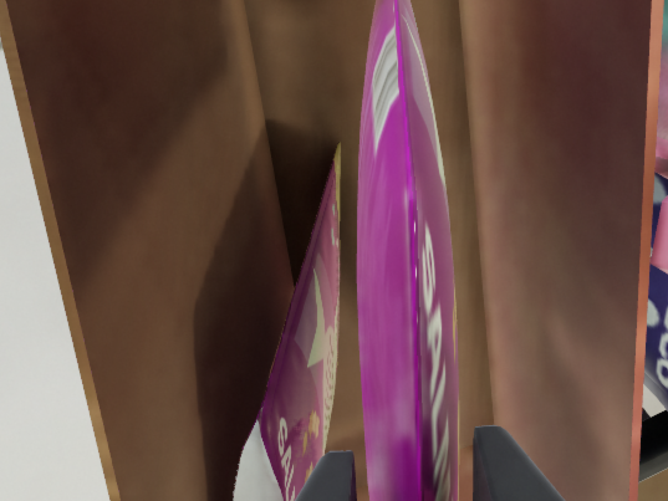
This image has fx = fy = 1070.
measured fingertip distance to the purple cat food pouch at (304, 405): 16cm.
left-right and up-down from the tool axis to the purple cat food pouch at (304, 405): Left 2cm and down 9cm.
